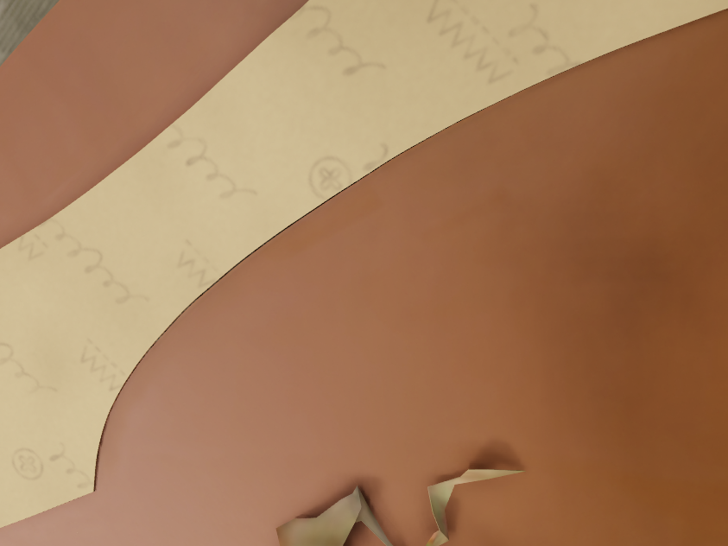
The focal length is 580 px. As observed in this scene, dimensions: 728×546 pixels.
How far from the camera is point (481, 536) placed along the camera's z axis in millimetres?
250

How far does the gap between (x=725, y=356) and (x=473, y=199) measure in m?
0.11

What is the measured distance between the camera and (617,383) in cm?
21.8

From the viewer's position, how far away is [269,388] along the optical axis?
252mm

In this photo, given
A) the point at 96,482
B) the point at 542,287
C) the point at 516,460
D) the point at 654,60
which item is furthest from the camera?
the point at 96,482

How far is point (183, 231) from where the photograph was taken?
0.24 meters

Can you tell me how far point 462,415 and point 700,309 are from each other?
0.10 metres

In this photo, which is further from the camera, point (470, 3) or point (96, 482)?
point (96, 482)

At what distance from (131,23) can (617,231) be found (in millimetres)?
199

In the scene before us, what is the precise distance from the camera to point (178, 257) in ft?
0.80

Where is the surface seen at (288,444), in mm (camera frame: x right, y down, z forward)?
(-32, 74, 258)

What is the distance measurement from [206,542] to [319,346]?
0.12 meters

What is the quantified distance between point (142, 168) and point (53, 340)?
0.309 ft

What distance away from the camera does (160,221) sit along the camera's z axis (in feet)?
0.79

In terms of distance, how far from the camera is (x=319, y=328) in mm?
239

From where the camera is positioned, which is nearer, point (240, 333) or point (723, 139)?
point (723, 139)

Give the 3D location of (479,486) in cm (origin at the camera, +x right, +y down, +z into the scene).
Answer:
(4.8, 8.8, 24.3)

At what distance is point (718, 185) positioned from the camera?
7.53 inches

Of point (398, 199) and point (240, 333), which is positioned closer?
point (398, 199)

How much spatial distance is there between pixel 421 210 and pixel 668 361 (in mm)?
107

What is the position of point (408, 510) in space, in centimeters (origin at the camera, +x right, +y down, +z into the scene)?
(1.9, 10.1, 25.4)

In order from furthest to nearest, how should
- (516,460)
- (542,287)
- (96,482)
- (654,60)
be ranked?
(96,482) > (516,460) > (542,287) > (654,60)

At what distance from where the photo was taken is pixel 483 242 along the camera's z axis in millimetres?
214
